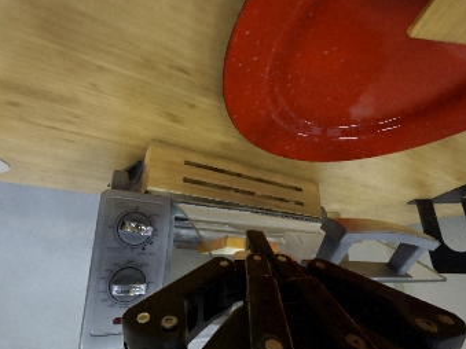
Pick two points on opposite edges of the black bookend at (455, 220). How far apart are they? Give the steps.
Actual size ≈ 16.4 cm
Endpoints: (455, 188), (455, 273)
Size in pixels = 273 - 188 = 85 px
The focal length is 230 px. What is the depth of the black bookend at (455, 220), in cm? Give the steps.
Distance = focal length * actual size / size in pixels = 230 * 16.4 / 85 = 44.4 cm
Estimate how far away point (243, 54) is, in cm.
15.8
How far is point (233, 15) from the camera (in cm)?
15.5
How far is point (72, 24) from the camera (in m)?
0.16
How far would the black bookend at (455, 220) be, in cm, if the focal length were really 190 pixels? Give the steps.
Distance = focal length * actual size / size in pixels = 190 * 16.4 / 85 = 36.7 cm
